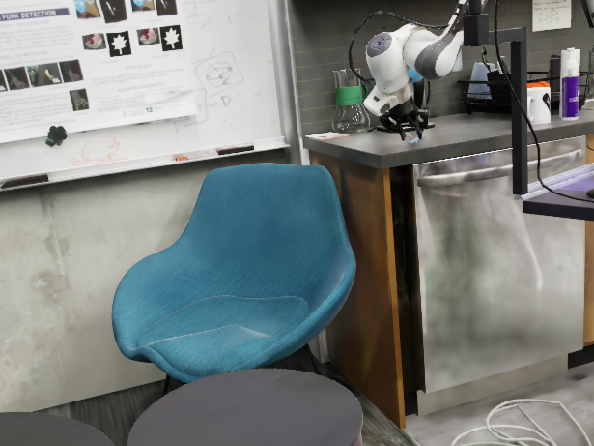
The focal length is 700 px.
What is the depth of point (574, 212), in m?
1.492
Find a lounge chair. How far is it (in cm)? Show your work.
Position in the image: (243, 242)
Edges: (115, 292), (355, 259)
Apparent size = sqrt((355 - 115)^2 + (292 - 259)^2) = 242 px
True size: about 75.5 cm
Depth = focal length * true size / apparent size = 700 * 75.5 / 242 = 218.4 cm
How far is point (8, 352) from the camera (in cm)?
245.0
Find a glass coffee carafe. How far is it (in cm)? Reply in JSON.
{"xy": [354, 118], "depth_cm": 236.4}
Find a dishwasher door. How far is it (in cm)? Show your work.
Position in the image: (466, 263)
Edges: (491, 151), (504, 371)
Apparent size = sqrt((504 - 491)^2 + (371 - 151)^2) = 220 px
True size: about 70.0 cm
Depth = focal length * true size / apparent size = 700 * 70.0 / 220 = 222.7 cm
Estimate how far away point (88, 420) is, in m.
2.442
